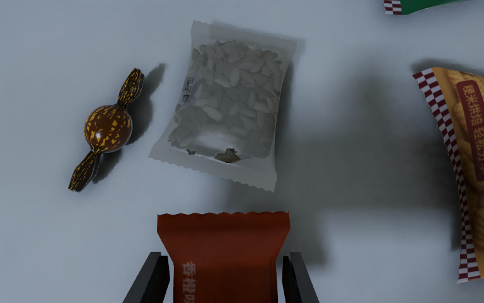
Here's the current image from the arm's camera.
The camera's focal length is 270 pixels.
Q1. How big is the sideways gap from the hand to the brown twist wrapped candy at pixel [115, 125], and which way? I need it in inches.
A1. 2.4 left

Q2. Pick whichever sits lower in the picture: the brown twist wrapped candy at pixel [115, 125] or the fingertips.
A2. the fingertips

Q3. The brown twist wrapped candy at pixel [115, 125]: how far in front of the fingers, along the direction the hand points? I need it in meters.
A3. 0.054

